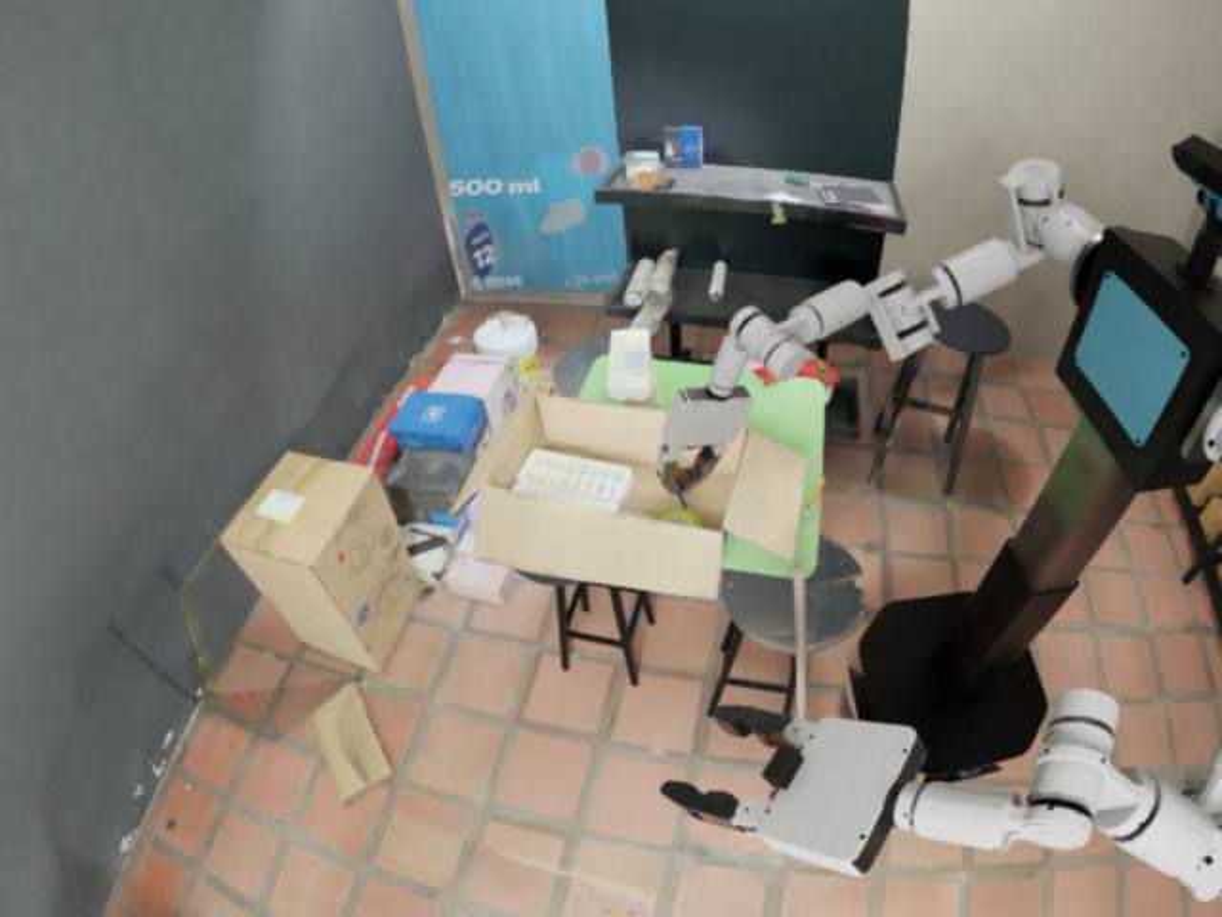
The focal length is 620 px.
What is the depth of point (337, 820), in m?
1.505
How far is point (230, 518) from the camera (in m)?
1.927
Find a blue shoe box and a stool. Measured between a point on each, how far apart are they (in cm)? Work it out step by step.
Blue shoe box: at (422, 428), depth: about 213.8 cm
Stool: at (957, 333), depth: about 180.9 cm
Difference in the image plane: about 182.8 cm
Depth difference = 213.8 - 180.9 = 32.9 cm
Total distance = sqrt(difference in the image plane^2 + depth difference^2) = sqrt(182.8^2 + 32.9^2) = 185.7 cm
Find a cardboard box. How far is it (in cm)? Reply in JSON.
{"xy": [396, 585], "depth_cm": 191.2}
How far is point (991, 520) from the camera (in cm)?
207.0
